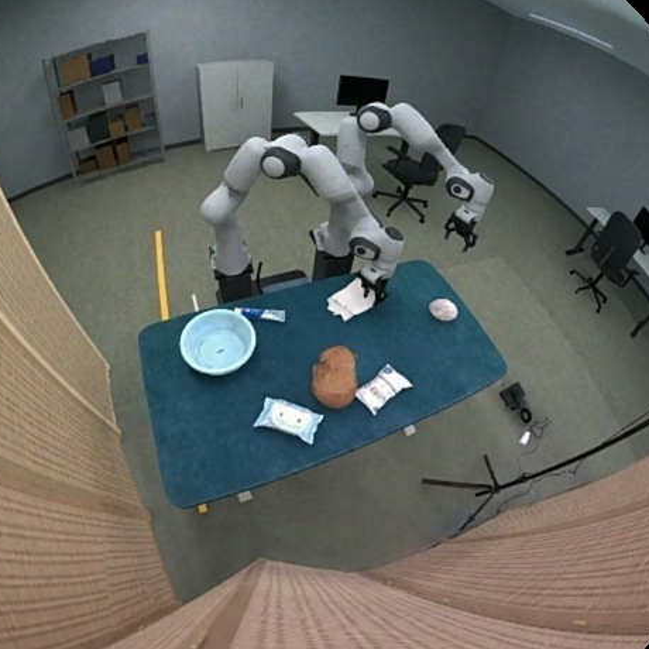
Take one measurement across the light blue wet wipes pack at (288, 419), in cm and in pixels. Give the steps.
Physical size ≈ 17.4 cm
Opposite edges: (262, 412), (315, 427)
Apparent size = √((315 − 262)² + (427 − 412)²) = 55 px
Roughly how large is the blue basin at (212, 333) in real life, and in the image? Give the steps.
Physical size ≈ 25.8 cm
Opposite edges: (180, 342), (255, 342)
Apparent size = 255 − 180 = 75 px
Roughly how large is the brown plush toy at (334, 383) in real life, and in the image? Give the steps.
Physical size ≈ 19.4 cm
Opposite edges: (333, 407), (336, 346)
Apparent size = √((336 − 333)² + (407 − 346)²) = 61 px
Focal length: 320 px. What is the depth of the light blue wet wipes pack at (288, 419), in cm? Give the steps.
Depth = focal length × physical size ÷ apparent size = 320 × 17.4 ÷ 55 = 101.2 cm
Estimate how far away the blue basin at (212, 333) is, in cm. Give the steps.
Depth = focal length × physical size ÷ apparent size = 320 × 25.8 ÷ 75 = 110.1 cm
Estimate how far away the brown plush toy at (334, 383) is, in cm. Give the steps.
Depth = focal length × physical size ÷ apparent size = 320 × 19.4 ÷ 61 = 101.8 cm
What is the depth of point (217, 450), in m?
0.947
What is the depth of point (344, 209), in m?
1.254
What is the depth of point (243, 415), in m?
1.022
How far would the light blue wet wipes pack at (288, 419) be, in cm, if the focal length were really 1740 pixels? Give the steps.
Depth = focal length × physical size ÷ apparent size = 1740 × 17.4 ÷ 55 = 550.5 cm
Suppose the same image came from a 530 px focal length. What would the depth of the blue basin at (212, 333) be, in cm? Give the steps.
Depth = focal length × physical size ÷ apparent size = 530 × 25.8 ÷ 75 = 182.3 cm
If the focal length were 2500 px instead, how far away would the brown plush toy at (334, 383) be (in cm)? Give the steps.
Depth = focal length × physical size ÷ apparent size = 2500 × 19.4 ÷ 61 = 795.1 cm
